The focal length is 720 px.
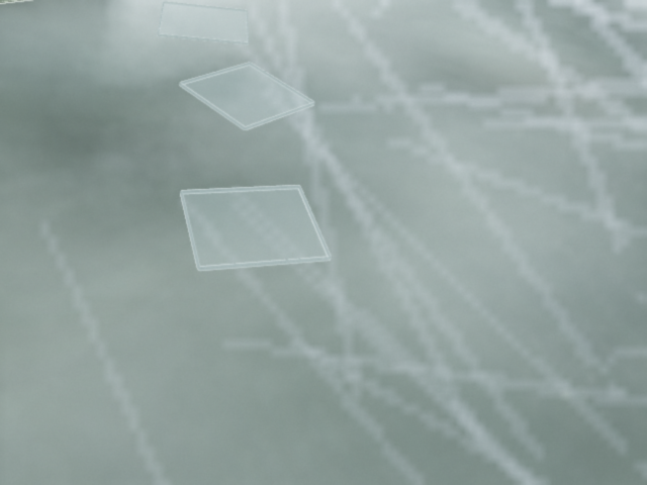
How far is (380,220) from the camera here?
301 mm

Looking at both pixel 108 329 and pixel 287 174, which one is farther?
pixel 287 174

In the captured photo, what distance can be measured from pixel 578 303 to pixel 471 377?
0.066 m

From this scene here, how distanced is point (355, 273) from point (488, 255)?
0.060m

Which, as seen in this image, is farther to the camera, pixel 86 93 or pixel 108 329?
pixel 86 93

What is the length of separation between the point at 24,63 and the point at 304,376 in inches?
9.14

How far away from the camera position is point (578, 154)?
371mm

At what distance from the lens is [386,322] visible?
0.255 m

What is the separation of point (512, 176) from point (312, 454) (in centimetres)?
18.9

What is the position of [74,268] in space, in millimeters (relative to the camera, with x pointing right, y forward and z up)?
(-87, 252, -9)

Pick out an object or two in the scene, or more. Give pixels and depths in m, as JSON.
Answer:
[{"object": "clear short divider", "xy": [245, 230], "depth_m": 0.280}]

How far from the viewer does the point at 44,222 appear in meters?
0.268

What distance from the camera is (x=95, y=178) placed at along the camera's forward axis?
0.964 feet

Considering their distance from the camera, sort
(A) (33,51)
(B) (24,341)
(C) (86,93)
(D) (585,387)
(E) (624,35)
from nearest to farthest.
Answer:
(B) (24,341)
(D) (585,387)
(C) (86,93)
(A) (33,51)
(E) (624,35)

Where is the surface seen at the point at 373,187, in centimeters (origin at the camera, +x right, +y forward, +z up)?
(2.2, 31.9, 2.4)

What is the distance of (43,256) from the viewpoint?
25.5cm

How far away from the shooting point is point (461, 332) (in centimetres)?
25.6

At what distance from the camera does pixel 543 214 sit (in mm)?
323
